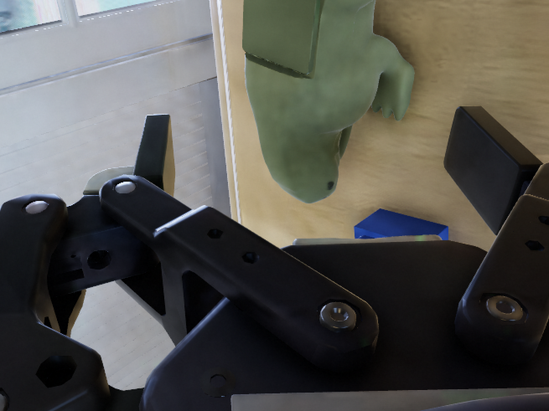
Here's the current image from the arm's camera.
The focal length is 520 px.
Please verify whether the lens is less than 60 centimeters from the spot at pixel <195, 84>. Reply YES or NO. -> NO.
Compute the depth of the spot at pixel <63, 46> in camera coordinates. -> 118 centimeters.
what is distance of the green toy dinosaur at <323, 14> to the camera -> 15 centimeters.
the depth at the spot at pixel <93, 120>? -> 129 centimeters.
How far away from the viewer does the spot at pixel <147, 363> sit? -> 173 centimeters.
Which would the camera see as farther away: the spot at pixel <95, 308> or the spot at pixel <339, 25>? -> The spot at pixel <95, 308>.
